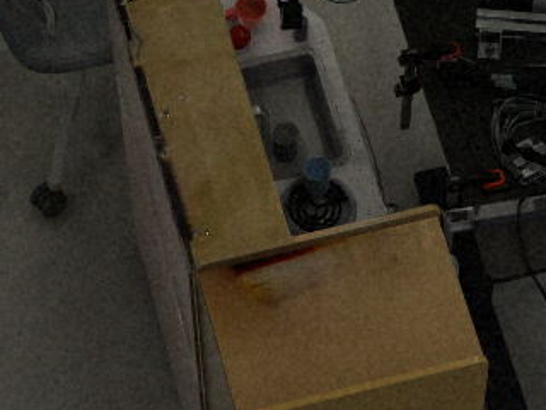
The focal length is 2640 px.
Let me know the depth of the blue cup near (314, 169). Use a full sentence.
The blue cup near (314, 169) appears at a camera distance of 458 centimeters.
Give the depth of the grey cable near (529, 106) relative to the camera. Use a full sentence.
The camera is separated from the grey cable near (529, 106) by 448 centimeters.
Which of the point at (41, 323) or the point at (534, 228) is the shorter distance from the camera? Use a full sentence.
Depth-wise, of the point at (41, 323) and the point at (534, 228), the nearer is the point at (534, 228).
Which is farther out, the point at (212, 275) or the orange-red cup near (253, 14)? Use a full sentence.
When the point at (212, 275) and the orange-red cup near (253, 14) are compared by camera distance, the farther is the orange-red cup near (253, 14).
Work out how far the point at (412, 26) is from the camera's viewpoint. Use a full sentence.
Seen from the camera, the point at (412, 26) lies at a depth of 461 centimeters.
